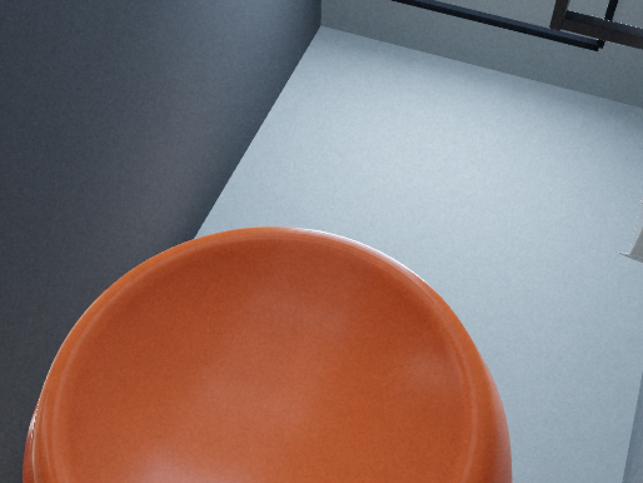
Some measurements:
Given 0.06 metres, is the spot at (387, 317) nearer the camera than that? Reply YES or NO. NO
How far is the spot at (342, 360) from where the picture was taken? Give it in m. Number only. 0.102
How far away does the spot at (153, 268) sit from the point where this was shot? Give it in m. Number only. 0.108
distance camera the spot at (268, 315)
Give it in m. Number only. 0.105
